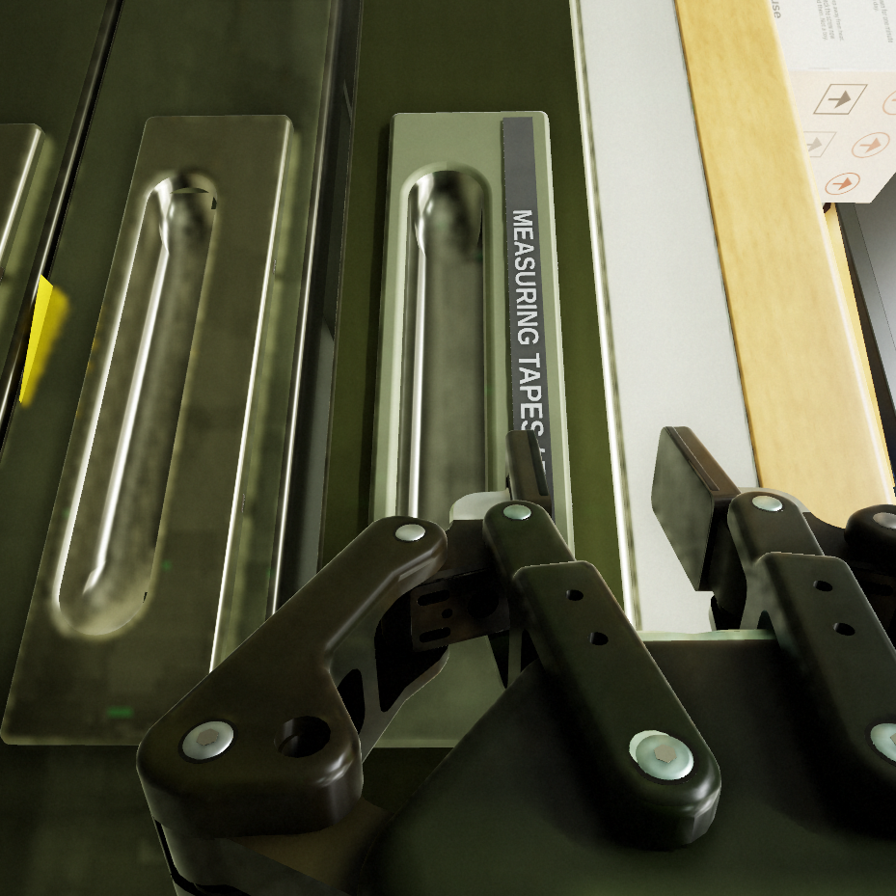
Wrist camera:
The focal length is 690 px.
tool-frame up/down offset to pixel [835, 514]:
0.021 metres down
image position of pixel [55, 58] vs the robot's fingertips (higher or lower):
higher
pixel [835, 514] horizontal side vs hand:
right
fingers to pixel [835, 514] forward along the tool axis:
0.012 metres
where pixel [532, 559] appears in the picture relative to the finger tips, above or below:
below
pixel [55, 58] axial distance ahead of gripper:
0.155 metres
